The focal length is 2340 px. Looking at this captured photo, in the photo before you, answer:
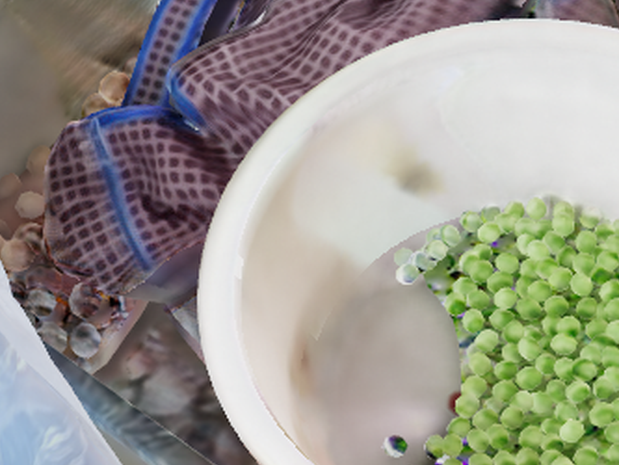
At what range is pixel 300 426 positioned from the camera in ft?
3.38

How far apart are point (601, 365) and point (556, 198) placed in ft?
0.29

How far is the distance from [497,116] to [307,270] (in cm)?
11.0

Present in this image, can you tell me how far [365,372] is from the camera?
3.482 feet

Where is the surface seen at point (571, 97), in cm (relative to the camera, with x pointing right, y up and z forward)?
(11.7, 6.0, 104.8)

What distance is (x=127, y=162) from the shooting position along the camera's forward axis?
1.23m

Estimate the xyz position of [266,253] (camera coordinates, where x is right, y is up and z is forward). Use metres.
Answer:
(-0.018, -0.009, 1.010)

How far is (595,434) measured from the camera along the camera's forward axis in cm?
103.0

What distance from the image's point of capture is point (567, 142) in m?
1.07

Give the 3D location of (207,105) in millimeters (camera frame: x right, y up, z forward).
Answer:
(-53, 65, 1203)

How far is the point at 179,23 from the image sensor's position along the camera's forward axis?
134.7 centimetres

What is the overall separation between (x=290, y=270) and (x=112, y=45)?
0.39 metres

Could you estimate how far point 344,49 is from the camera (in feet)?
3.91

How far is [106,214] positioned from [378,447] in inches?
10.17

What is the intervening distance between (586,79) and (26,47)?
0.41m

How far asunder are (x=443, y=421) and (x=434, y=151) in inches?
4.81

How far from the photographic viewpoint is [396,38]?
3.907ft

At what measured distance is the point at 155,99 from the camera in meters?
1.34
